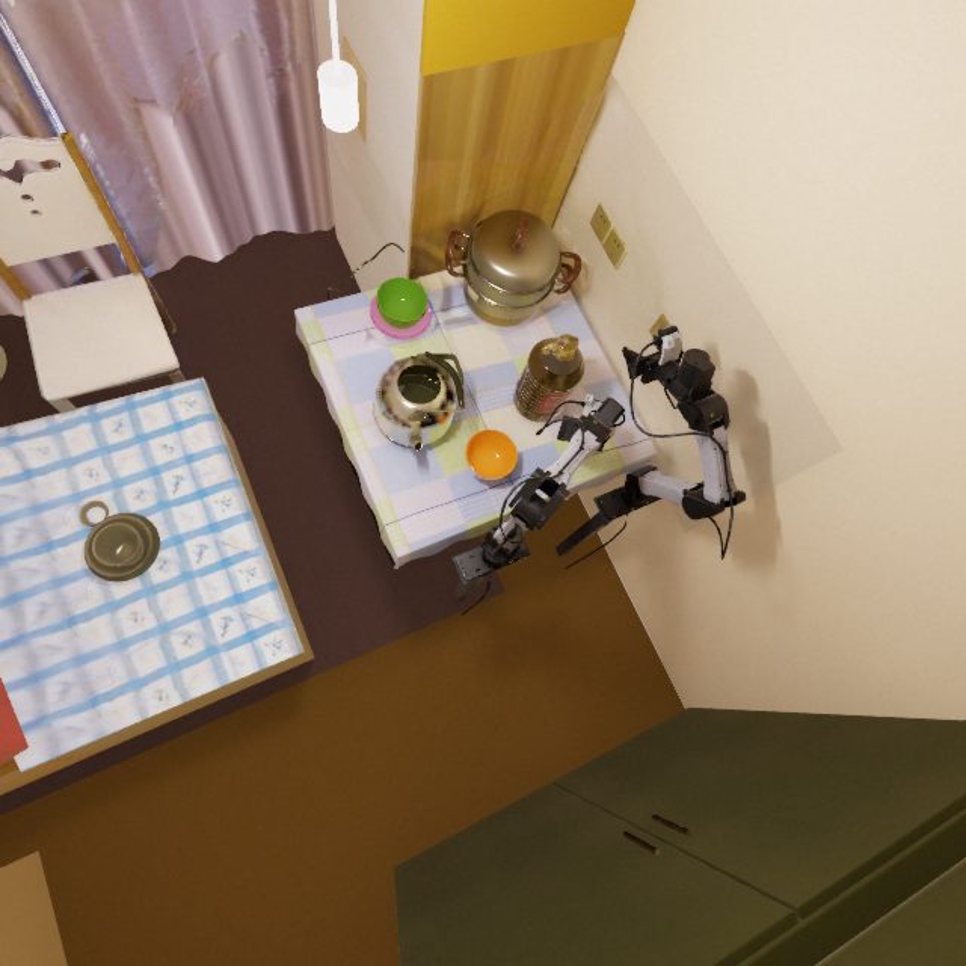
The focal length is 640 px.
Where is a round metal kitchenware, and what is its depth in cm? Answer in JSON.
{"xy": [112, 545], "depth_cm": 185.7}
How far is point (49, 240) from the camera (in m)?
1.989
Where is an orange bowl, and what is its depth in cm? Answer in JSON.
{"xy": [492, 453], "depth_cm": 188.2}
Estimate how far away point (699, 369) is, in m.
1.357
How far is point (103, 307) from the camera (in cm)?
215.9
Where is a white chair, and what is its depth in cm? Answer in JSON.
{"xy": [133, 346], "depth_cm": 213.2}
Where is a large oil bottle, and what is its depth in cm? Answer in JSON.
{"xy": [538, 397], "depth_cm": 179.2}
